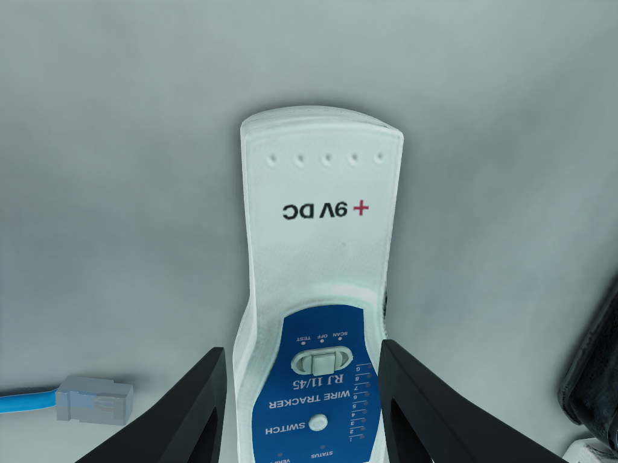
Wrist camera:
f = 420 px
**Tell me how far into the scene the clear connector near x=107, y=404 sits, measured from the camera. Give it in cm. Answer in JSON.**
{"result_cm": 13.6}

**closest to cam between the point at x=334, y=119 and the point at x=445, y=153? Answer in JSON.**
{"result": "point at x=334, y=119"}

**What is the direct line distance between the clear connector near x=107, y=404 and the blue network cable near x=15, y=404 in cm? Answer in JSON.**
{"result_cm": 2.9}

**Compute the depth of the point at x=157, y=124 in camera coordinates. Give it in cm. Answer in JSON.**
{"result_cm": 11.5}

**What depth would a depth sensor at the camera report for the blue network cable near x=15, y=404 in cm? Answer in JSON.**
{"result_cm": 13.5}

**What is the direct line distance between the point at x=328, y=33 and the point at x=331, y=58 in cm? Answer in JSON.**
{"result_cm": 0.7}

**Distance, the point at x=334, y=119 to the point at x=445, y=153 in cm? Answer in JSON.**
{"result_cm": 5.2}

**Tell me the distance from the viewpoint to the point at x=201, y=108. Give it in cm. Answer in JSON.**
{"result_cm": 11.6}

